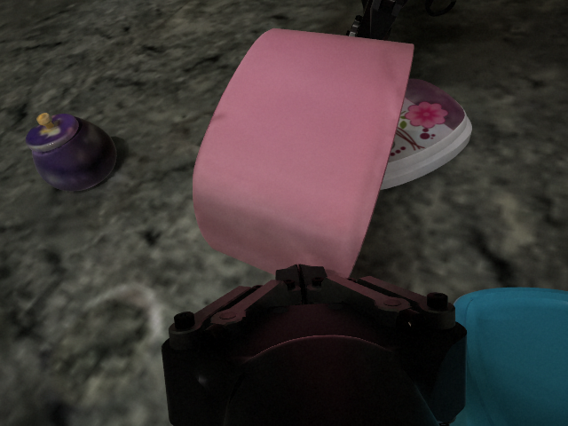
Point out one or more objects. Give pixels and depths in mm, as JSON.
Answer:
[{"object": "small purple jar", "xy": [87, 145], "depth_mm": 450}, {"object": "pink plastic container", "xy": [321, 184], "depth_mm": 193}]

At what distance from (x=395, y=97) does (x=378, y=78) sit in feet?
0.056

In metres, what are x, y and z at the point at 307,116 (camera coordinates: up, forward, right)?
(0.051, 0.205, 0.013)

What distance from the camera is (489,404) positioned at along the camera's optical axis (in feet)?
0.601

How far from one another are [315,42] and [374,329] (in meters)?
0.189

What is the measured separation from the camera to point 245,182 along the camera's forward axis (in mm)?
202

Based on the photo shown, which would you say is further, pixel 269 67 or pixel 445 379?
pixel 269 67

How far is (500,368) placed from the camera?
0.199 meters

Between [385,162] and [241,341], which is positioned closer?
[241,341]

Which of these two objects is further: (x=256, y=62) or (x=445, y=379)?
(x=256, y=62)

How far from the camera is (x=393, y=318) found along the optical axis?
4.59 inches

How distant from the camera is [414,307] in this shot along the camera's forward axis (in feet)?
0.400

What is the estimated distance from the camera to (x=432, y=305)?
0.377ft

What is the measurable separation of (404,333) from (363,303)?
0.019m

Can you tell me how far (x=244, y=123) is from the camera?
20.8 centimetres

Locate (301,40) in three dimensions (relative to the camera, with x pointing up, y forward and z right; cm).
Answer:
(10.9, 24.3, 1.1)

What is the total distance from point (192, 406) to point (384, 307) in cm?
6.3

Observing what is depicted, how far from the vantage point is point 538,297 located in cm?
22.5
